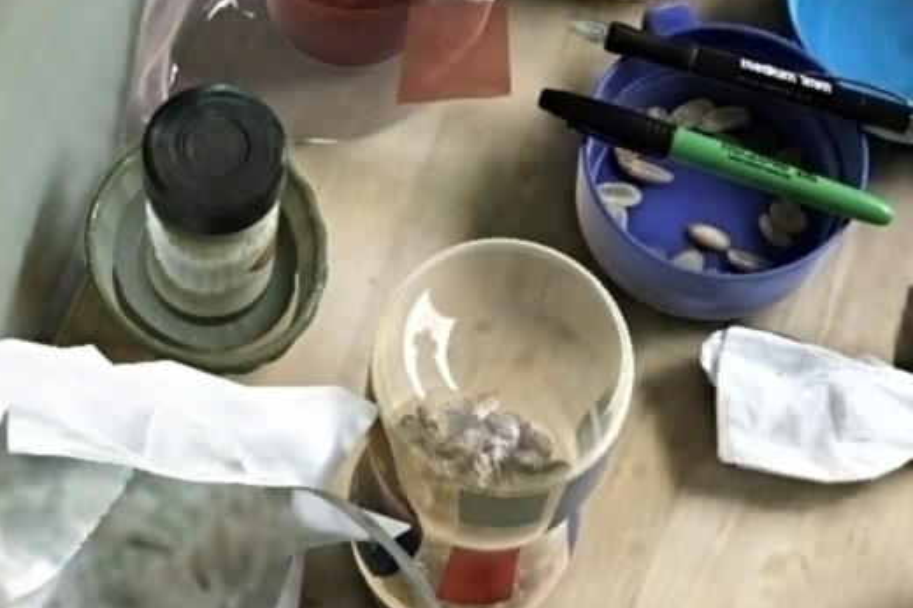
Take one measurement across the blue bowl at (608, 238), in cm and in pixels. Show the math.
True span ≈ 9.0 cm
Opposite edges: (576, 204), (804, 281)
Apparent span = √((804 - 576)² + (281 - 204)²) = 241 px
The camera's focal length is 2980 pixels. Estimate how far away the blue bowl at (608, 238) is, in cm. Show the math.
Distance from the camera = focal length · true span / apparent span = 2980 · 9.0 / 241 = 111.3 cm
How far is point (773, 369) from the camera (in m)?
1.11
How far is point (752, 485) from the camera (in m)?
1.11
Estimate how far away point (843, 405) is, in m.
1.09
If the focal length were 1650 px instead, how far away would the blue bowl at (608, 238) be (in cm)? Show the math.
Distance from the camera = focal length · true span / apparent span = 1650 · 9.0 / 241 = 61.6 cm
